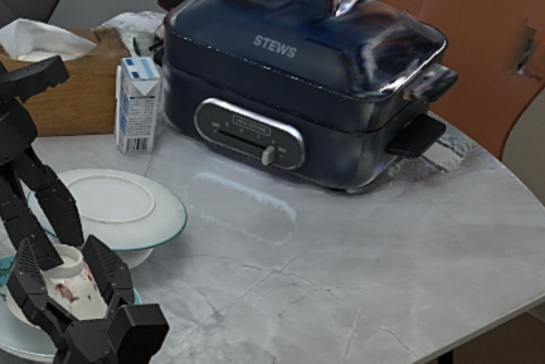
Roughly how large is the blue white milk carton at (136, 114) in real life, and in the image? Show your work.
Actual size ≈ 12.3 cm
Edge pixels: (134, 154), (139, 57)
Size in the image = sqrt((139 - 134)^2 + (154 - 57)^2) = 97 px
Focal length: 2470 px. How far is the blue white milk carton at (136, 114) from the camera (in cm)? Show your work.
Distance = focal length * actual size / size in the image = 2470 * 12.3 / 97 = 313.2 cm
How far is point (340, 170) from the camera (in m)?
3.063
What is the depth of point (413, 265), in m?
2.973
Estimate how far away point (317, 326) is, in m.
2.840
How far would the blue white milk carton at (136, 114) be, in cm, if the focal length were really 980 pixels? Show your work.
Distance = focal length * actual size / size in the image = 980 * 12.3 / 97 = 124.3 cm
